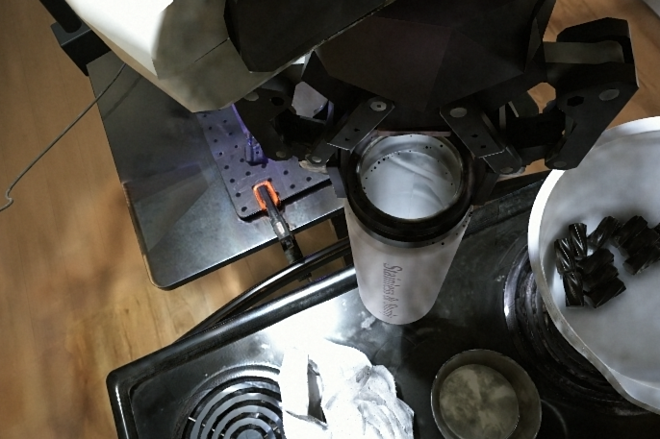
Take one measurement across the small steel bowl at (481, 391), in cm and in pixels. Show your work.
True size ≈ 11.3 cm
Opposite edges: (431, 404), (541, 404)
Apparent size = 541 - 431 = 110 px
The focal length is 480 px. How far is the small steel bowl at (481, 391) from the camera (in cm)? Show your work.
Depth = focal length × true size / apparent size = 480 × 11.3 / 110 = 49.3 cm
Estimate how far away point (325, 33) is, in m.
0.074
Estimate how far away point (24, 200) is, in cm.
182.0
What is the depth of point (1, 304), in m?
1.675
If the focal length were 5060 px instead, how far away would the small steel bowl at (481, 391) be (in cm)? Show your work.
Depth = focal length × true size / apparent size = 5060 × 11.3 / 110 = 519.8 cm
